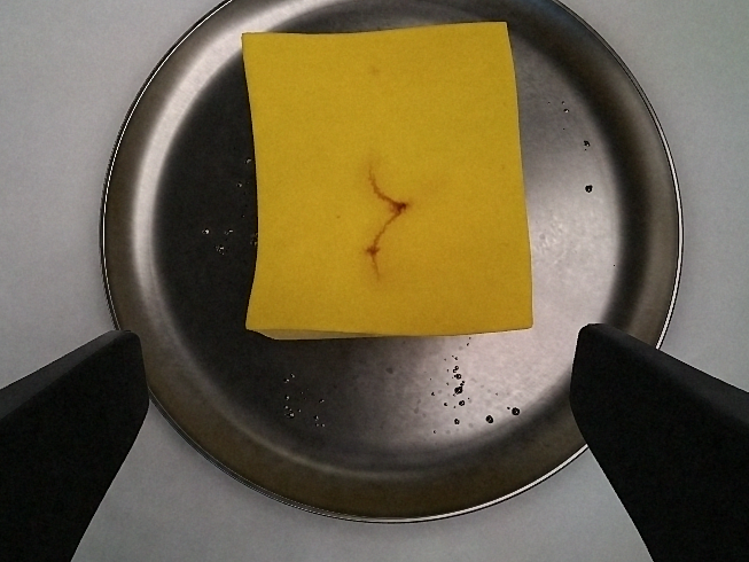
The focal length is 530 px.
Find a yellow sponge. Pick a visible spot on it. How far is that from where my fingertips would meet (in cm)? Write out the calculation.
Where the fingertips would meet: at (362, 365), depth ≈ 12.2 cm
Yellow sponge: at (393, 182), depth ≈ 19.3 cm
Forward = object depth - fingertip depth = 19.3 - 12.2 = 7.1 cm
Right of the fingertips ≈ 0.9 cm
Down from the fingertips ≈ -5.0 cm
Straight-line distance = √(forward² + right² + down²) = √(7.1² + 0.9² + (-5.0)²) = 8.7 cm
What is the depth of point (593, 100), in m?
0.259
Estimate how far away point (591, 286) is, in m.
0.248
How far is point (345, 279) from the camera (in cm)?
18.8
